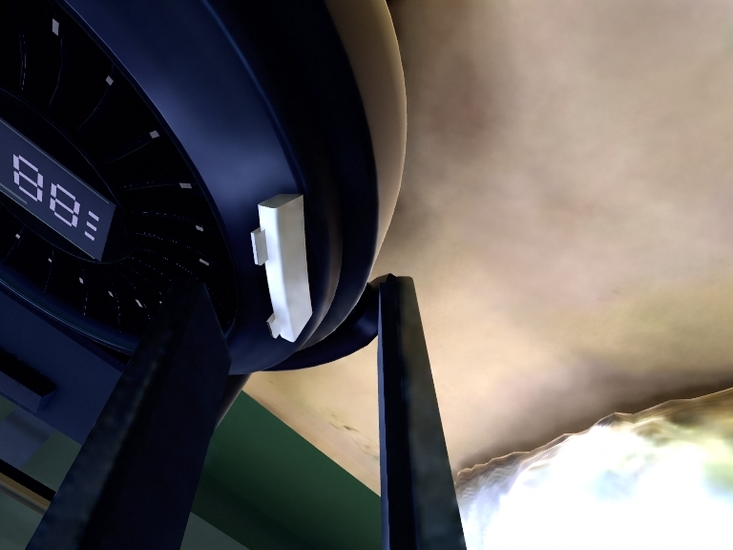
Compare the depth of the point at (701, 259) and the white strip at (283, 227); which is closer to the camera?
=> Comparing the point at (701, 259) with the white strip at (283, 227), the nearer to the camera is the white strip at (283, 227).
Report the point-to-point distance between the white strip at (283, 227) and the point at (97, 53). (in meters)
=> Measured in 3D, the distance from the white strip at (283, 227) to the point at (97, 53) is 0.064 meters.
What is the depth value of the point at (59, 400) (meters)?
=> The point at (59, 400) lies at roughly 0.216 meters from the camera.
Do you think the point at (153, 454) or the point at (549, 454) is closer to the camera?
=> Depth-wise, of the point at (153, 454) and the point at (549, 454), the nearer is the point at (153, 454).
